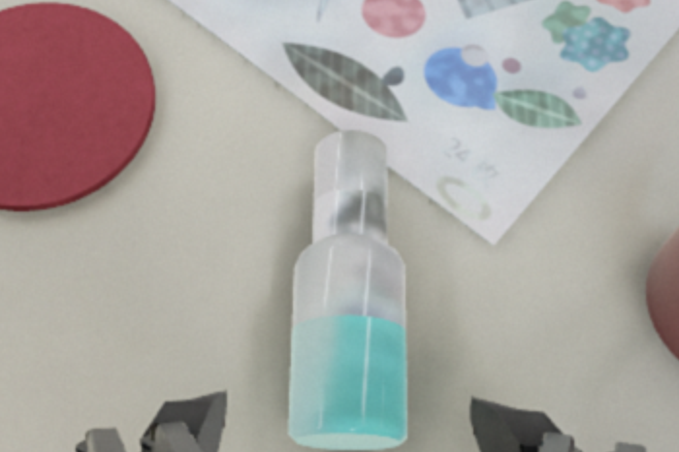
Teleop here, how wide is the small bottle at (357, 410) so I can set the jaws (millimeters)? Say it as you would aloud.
thirty-five millimetres
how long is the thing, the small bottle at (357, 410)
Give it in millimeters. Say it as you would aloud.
eighty-two millimetres
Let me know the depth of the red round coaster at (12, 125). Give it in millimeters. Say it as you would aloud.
two hundred eighty-two millimetres
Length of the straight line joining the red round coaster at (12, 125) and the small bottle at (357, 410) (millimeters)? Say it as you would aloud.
one hundred seventy-three millimetres
